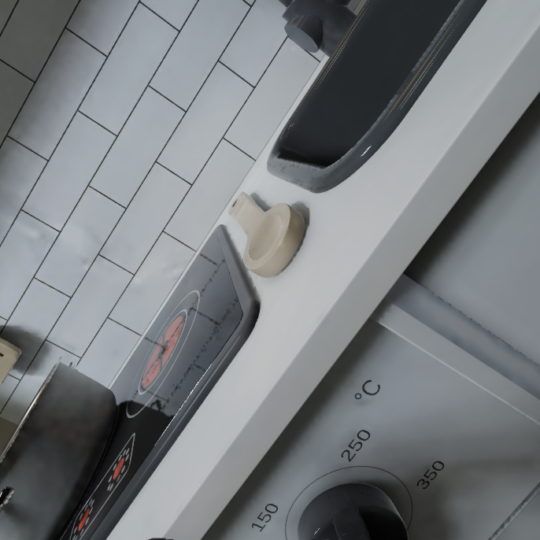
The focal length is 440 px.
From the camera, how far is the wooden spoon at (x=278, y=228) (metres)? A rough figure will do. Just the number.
0.20
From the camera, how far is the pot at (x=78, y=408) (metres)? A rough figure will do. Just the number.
0.27
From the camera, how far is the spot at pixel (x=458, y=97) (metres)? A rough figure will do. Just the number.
0.14
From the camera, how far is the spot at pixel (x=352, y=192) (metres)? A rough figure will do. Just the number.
0.17
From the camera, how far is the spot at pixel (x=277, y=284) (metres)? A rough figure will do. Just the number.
0.18
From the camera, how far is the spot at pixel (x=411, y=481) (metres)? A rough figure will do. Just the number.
0.18
